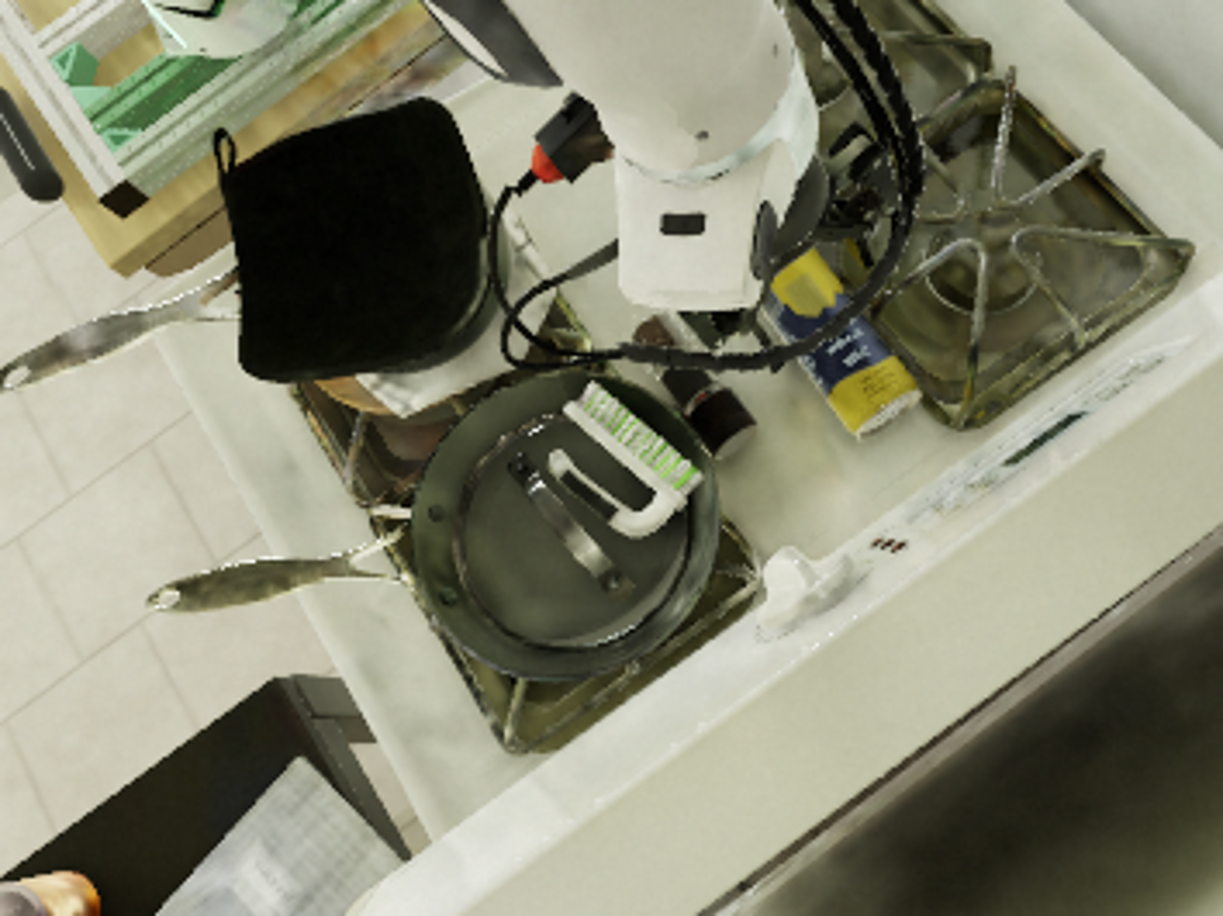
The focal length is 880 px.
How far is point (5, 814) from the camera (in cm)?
160.2
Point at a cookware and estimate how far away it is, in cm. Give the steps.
Location: (526, 572)
Edges: (466, 478), (661, 608)
Size in pixels = √((661 − 466)² + (608 − 478)²) = 234 px
True size ≈ 16.6 cm
Distance = focal length × true size ÷ size in pixels = 880 × 16.6 ÷ 234 = 62.4 cm
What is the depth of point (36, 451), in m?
1.77
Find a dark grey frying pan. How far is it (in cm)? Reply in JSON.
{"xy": [430, 547], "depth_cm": 59.6}
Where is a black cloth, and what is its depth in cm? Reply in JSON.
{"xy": [374, 202], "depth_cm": 59.1}
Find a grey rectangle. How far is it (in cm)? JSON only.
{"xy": [309, 890], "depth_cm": 77.6}
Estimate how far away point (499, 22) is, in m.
0.34
